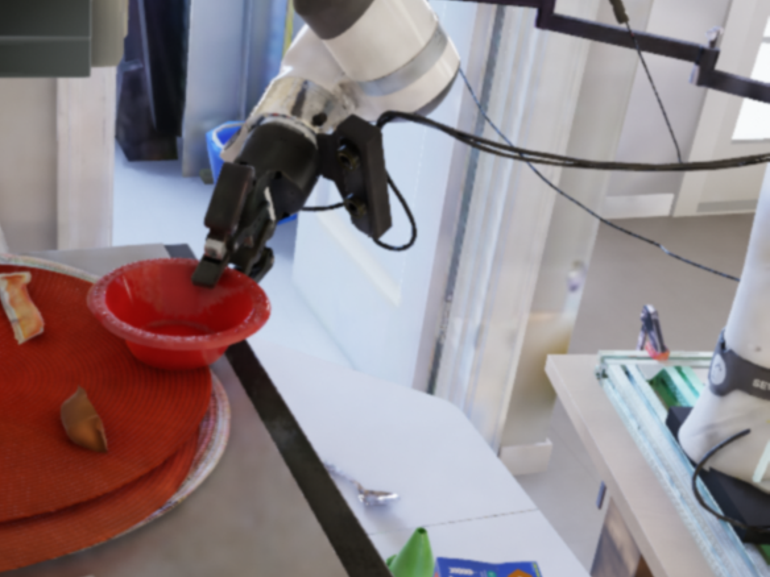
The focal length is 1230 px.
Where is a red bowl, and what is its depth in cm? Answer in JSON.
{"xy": [158, 326], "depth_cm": 106.3}
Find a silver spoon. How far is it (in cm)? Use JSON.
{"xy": [369, 495], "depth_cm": 139.7}
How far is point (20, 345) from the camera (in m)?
1.019
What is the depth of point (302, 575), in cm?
82.3
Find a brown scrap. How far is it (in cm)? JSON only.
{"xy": [87, 424], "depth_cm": 89.5}
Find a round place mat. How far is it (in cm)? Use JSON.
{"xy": [208, 422], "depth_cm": 95.3}
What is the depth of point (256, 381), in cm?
103.3
